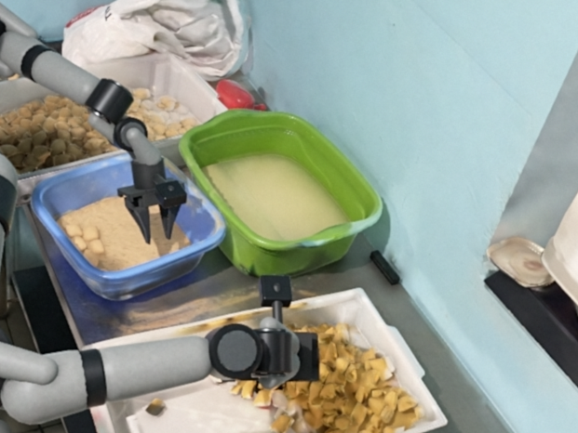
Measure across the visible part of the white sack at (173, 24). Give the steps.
Real size ≈ 39.2 cm
Edges: (79, 13), (248, 33)
Apparent size = √((248 − 79)² + (33 − 13)²) = 170 px
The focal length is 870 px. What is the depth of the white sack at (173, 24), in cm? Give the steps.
Depth = focal length × real size ÷ apparent size = 870 × 39.2 ÷ 170 = 200.6 cm
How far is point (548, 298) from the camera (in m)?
1.38
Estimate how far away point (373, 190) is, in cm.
167.5
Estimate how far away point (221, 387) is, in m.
1.41
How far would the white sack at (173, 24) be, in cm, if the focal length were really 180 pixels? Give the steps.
Depth = focal length × real size ÷ apparent size = 180 × 39.2 ÷ 170 = 41.5 cm
